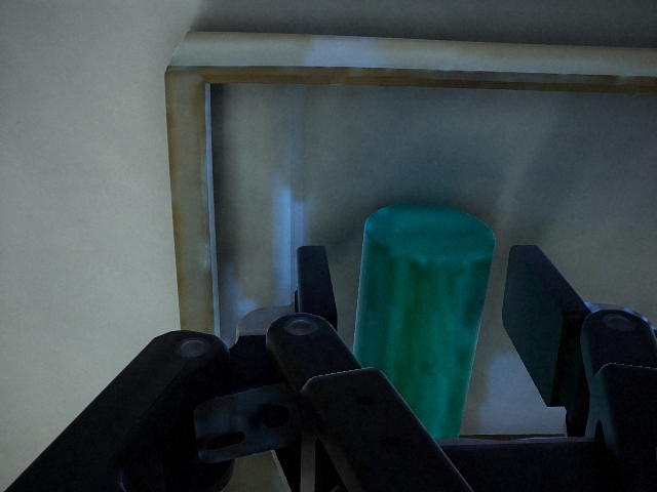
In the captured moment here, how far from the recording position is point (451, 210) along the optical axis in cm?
18.1

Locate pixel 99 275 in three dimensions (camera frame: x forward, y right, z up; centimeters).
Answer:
(20.9, -6.7, -0.9)

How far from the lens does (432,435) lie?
180 millimetres

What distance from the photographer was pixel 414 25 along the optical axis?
17.9 cm

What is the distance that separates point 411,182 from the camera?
0.180 m

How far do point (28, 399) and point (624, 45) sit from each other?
205 mm

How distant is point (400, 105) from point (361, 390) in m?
0.089

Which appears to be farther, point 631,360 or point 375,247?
point 375,247

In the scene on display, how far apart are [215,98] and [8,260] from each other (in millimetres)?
89

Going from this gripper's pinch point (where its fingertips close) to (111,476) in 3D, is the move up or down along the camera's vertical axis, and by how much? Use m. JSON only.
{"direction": "down", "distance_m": 0.021}

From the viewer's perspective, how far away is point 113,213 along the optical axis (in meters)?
0.200

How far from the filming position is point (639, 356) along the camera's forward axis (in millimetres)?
117

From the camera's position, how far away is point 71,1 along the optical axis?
0.569ft

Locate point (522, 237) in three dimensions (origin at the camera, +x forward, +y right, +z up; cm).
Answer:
(18.9, 5.1, 0.2)

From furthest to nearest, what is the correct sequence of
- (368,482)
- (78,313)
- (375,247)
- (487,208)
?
(78,313), (487,208), (375,247), (368,482)

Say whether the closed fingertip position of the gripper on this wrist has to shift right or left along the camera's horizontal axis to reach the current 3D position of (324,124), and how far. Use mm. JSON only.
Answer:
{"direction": "left", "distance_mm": 22}

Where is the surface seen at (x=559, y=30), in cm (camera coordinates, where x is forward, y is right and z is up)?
(18.1, 5.9, 5.5)

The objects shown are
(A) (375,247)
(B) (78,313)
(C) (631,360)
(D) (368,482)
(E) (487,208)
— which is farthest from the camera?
(B) (78,313)

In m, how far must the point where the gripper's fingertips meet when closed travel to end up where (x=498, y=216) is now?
0.030

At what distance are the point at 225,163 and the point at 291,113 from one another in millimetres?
19

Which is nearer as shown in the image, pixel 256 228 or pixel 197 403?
pixel 197 403

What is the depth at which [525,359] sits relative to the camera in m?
0.160

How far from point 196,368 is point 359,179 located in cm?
8.0

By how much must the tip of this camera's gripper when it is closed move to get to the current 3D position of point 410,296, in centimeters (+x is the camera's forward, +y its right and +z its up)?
(-1.3, -0.3, -0.4)

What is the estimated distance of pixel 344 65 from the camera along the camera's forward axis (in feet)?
0.458

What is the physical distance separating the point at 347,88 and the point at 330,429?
9.6cm

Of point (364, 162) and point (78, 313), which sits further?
point (78, 313)
